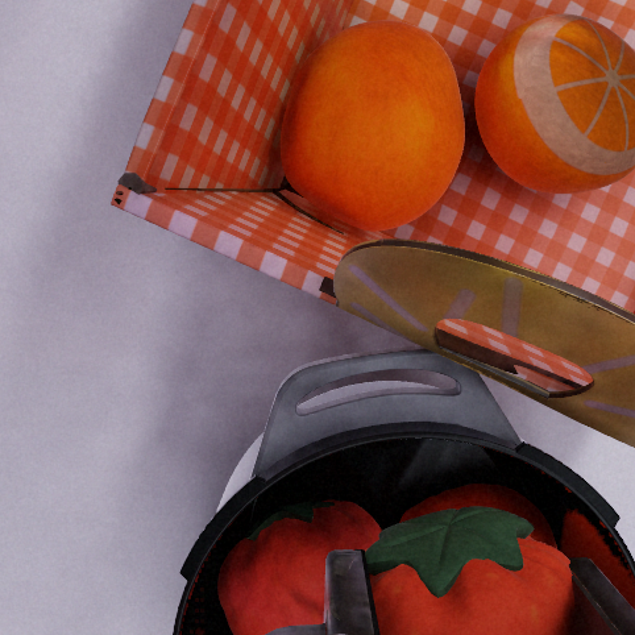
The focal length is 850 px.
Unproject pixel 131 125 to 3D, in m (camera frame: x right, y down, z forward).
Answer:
(-0.060, -0.061, 0.278)

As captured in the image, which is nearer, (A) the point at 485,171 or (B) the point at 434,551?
(B) the point at 434,551

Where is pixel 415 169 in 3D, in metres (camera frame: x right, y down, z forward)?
(0.026, -0.039, 0.228)

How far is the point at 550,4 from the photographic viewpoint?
27.1 cm

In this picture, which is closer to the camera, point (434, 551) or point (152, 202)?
point (434, 551)

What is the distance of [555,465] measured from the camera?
189 mm

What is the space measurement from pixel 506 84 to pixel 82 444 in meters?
0.172

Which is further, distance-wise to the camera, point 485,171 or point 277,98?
point 485,171

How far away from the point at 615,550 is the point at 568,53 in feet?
0.411

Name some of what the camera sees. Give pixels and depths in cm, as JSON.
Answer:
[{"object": "toy orange", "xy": [547, 120], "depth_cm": 22.1}, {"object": "orange fruit", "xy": [395, 102], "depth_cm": 22.2}]

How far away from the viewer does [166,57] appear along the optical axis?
0.911ft

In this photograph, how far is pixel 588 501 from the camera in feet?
0.624

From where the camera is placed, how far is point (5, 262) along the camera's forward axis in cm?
27.8

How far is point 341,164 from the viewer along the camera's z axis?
224 mm

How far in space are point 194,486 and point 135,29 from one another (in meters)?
0.149

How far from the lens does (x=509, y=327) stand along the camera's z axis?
16.5 centimetres

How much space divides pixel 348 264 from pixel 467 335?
39 mm

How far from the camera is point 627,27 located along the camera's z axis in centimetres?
27.2
